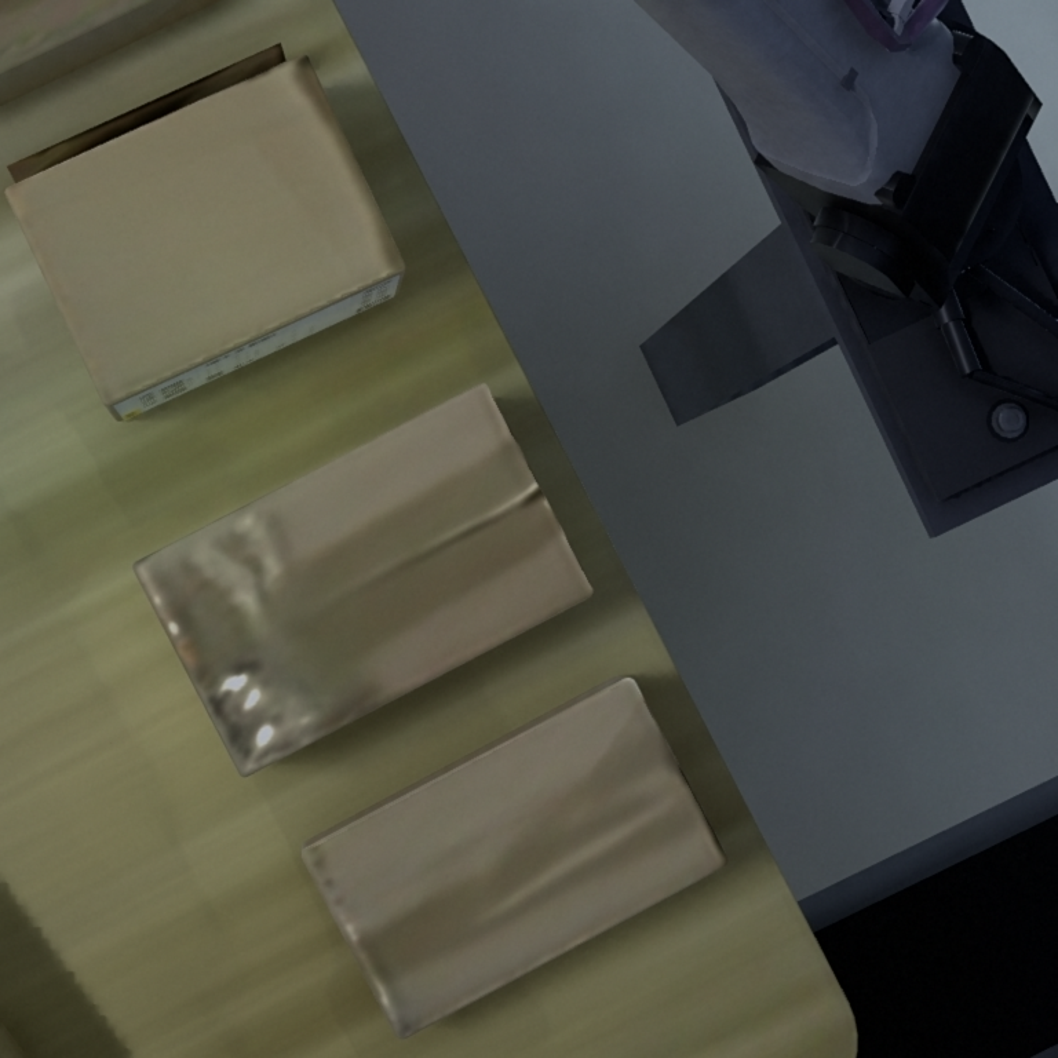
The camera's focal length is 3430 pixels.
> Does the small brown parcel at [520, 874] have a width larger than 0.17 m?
no
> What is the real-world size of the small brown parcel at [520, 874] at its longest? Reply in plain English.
It measures roughly 0.14 m.
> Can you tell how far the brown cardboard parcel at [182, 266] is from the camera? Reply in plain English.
Estimated at 1.20 m.
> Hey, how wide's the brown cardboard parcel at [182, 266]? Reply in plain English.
I'd say 0.12 m.
